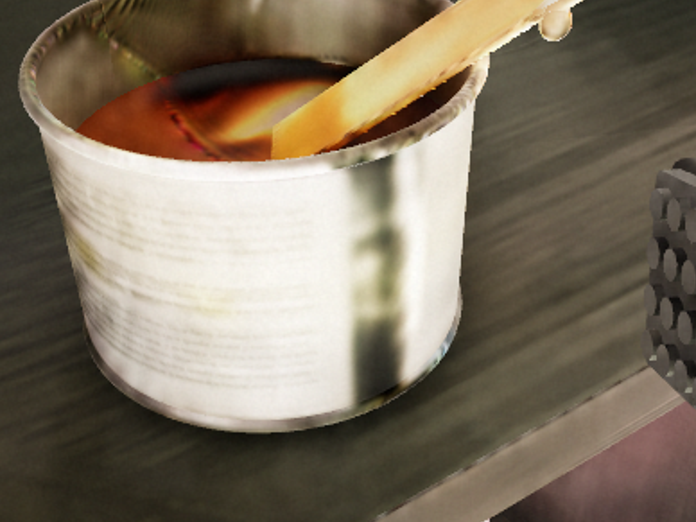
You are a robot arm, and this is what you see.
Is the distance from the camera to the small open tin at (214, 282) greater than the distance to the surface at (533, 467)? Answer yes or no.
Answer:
No
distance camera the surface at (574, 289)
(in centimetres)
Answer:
Around 17.6 centimeters.
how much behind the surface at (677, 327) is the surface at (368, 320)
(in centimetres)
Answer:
Roughly 4.6 centimeters.
